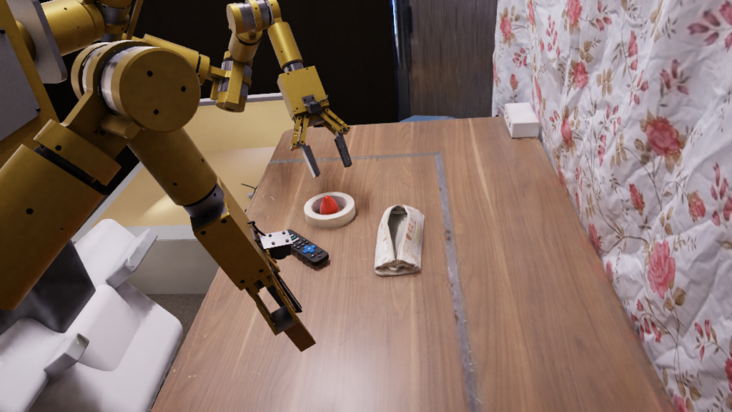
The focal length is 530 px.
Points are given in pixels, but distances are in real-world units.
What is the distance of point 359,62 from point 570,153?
1829 mm

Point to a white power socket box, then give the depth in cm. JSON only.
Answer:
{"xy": [526, 116], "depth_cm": 142.5}

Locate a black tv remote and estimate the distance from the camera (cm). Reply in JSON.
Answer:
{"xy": [304, 247], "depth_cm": 106.2}

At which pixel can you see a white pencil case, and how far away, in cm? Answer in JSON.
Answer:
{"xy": [395, 255], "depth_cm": 104.0}

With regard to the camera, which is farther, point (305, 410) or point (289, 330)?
point (305, 410)

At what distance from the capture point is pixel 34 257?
14.71 inches

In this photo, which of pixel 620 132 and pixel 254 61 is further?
pixel 254 61

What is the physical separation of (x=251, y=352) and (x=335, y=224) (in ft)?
1.193

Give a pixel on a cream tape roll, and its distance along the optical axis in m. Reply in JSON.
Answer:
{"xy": [312, 221], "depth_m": 1.151}

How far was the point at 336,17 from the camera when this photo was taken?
260.6 centimetres

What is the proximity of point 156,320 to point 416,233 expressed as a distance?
641mm

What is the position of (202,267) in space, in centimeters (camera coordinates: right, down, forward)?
(-70.4, 26.4, 226.6)

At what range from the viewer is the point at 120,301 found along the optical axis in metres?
1.140

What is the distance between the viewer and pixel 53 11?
1024mm

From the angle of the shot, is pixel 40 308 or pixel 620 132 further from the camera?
pixel 40 308

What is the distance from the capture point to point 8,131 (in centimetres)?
86.9

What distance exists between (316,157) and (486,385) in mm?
848

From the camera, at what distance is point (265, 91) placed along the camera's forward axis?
9.291 feet

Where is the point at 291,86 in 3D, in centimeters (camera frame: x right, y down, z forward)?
(-15.9, -25.4, 112.2)

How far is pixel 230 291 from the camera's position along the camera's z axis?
3.283 ft

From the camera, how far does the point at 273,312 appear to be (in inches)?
24.20
